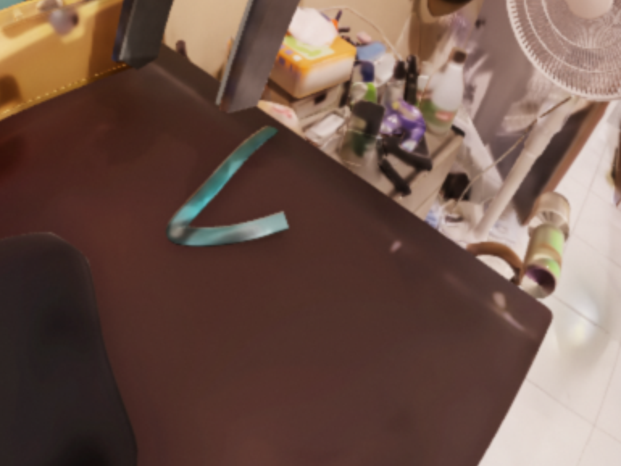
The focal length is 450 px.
Q: Tell me the distance from the viewpoint to the small yellow desk organiser at (2, 57). [mm] Answer in a sentence.
A: It's 222 mm away.
Q: Tell me the distance from the viewpoint to pixel (50, 55). [mm] Answer in a sentence.
A: It's 247 mm away.
Q: Tell me the distance from the viewpoint to the turquoise strap at (181, 226). [mm] Answer in a sentence.
A: It's 217 mm away.
Q: Tell me the distance from the viewpoint to pixel (294, 91). [mm] Answer in a sentence.
A: It's 607 mm away.
Q: Tell me the distance from the viewpoint to pixel (12, 384). [mm] Answer in a sentence.
A: It's 145 mm away.
Q: Tell me the distance from the viewpoint to pixel (42, 62). [mm] Answer in a sentence.
A: It's 246 mm away.
Q: Could you check which is nearer to the camera, pixel (294, 63) or pixel (94, 310)? Tell me briefly.
A: Pixel (94, 310), it seems.
Q: How much distance separates the camera from pixel (262, 55) (mm)? Answer in a sentence.
A: The camera is 157 mm from pixel (262, 55).
